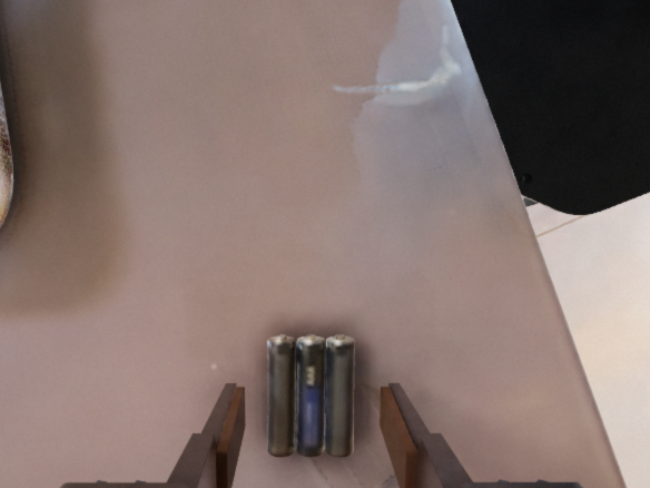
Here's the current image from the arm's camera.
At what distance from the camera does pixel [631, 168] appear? 0.667 m.
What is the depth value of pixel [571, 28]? 0.644 m.
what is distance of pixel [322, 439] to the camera 0.194 m.
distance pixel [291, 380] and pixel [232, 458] 0.044 m.
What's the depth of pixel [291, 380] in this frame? 0.190 m.
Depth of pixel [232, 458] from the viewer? 0.150 m.
